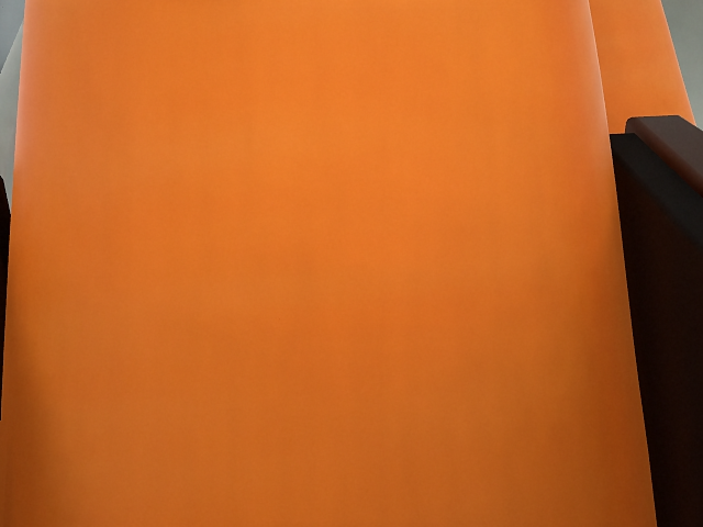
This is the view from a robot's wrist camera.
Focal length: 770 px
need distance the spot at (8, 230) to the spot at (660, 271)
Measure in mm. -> 50 millimeters
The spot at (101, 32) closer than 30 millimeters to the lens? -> no
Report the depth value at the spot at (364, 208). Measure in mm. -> 42 millimeters
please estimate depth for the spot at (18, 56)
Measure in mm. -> 102 millimeters
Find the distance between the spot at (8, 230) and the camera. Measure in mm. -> 62 millimeters
